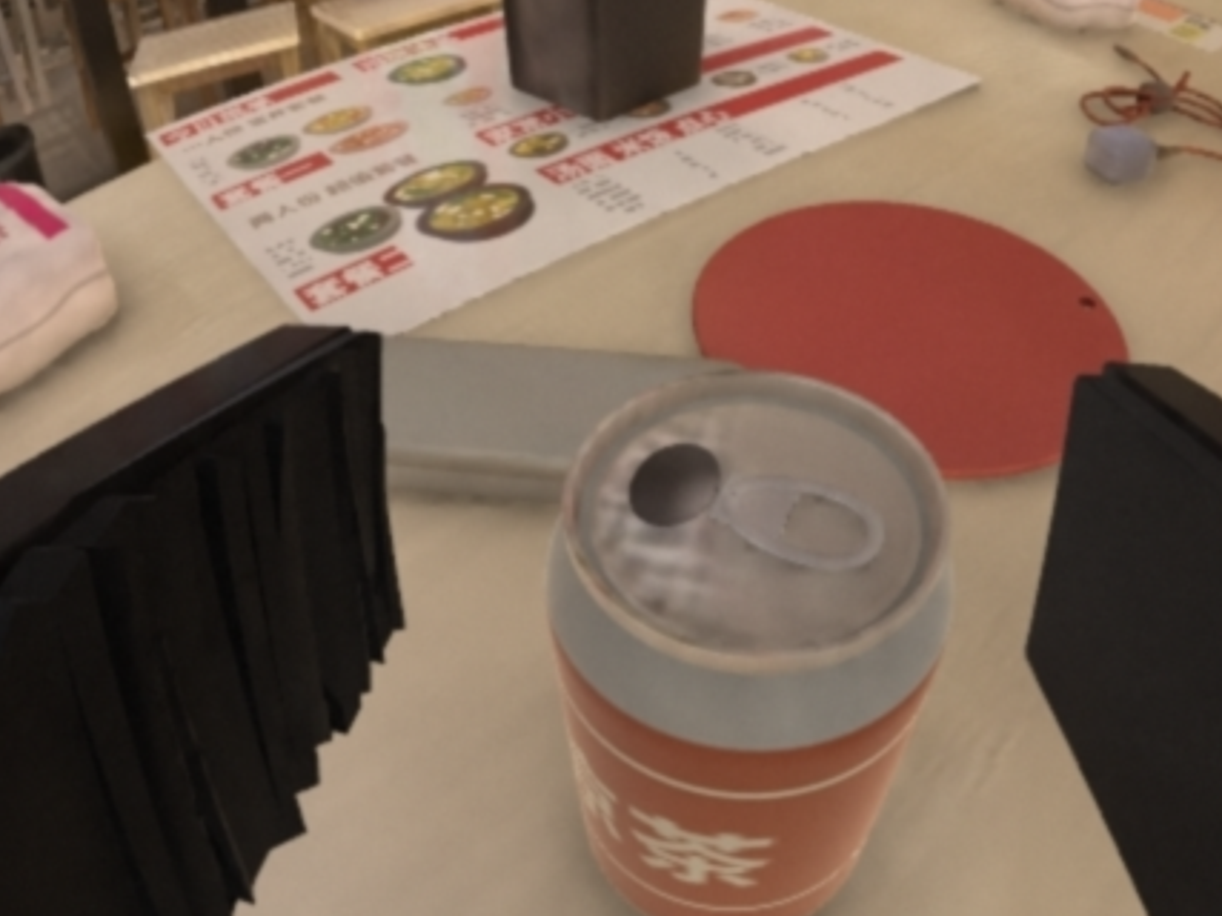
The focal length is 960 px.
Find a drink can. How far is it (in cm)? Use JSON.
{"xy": [691, 648], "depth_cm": 12.0}
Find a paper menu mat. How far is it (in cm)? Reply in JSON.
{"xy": [362, 196], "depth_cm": 43.4}
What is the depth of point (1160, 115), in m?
0.554
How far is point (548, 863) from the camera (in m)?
0.212
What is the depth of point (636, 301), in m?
0.376
